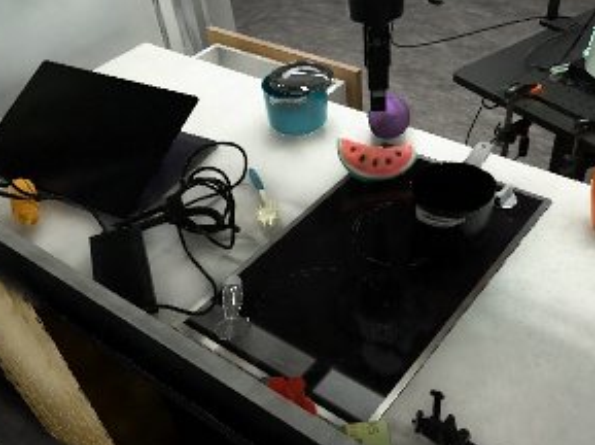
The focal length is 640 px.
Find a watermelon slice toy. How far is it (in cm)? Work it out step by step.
Location: (379, 157)
Edges: (339, 158), (411, 165)
Span in the image = sqrt((411 - 339)**2 + (165 - 158)**2) = 72 px
Real span ~ 11.1 cm
Distance from the camera = focal length * real span / span in the image = 640 * 11.1 / 72 = 98.7 cm
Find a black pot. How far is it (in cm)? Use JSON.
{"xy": [460, 207], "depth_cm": 94.5}
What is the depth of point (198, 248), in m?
0.94
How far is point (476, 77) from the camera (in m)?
1.49
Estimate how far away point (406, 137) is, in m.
1.10
